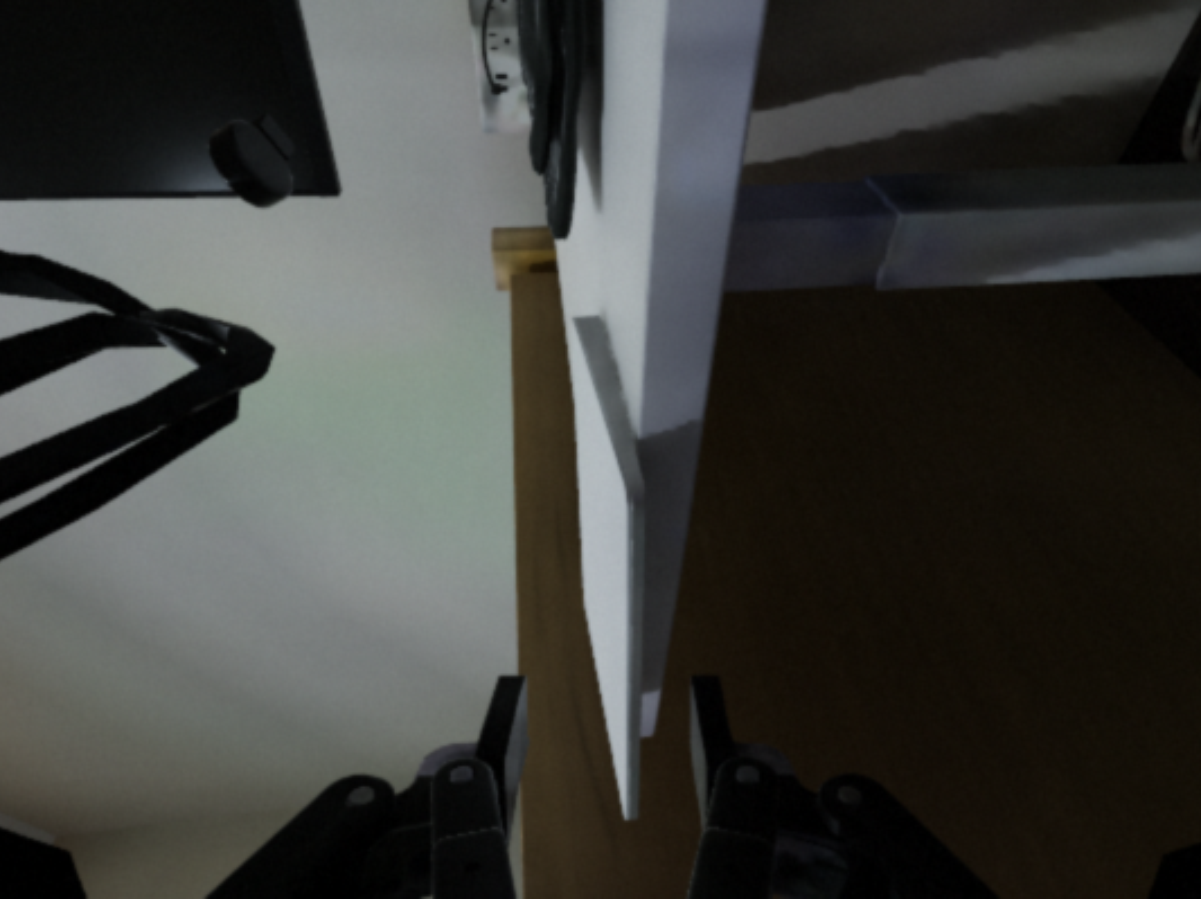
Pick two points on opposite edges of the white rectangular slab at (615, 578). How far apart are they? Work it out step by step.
Real size ≈ 17.5 cm
Endpoints: (604, 335), (627, 819)
Size in the image = √((627 - 604)² + (819 - 335)²) = 485 px
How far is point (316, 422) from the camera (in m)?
1.152
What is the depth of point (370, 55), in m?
0.774
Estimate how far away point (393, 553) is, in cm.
143.3
